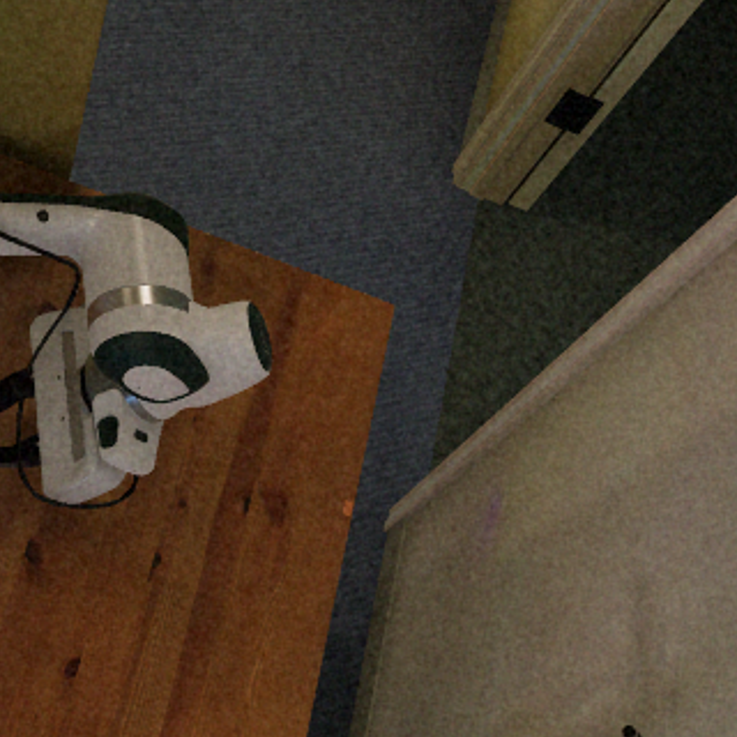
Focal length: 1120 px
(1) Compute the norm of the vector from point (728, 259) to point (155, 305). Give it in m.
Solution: 0.70 metres
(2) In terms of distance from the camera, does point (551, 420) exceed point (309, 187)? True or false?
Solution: false
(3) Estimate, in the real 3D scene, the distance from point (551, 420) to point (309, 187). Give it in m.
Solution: 1.10 metres
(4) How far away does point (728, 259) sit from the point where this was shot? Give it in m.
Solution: 1.33 metres
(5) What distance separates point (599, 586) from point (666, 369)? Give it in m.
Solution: 0.28 metres
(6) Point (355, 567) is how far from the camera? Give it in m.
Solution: 2.20 metres
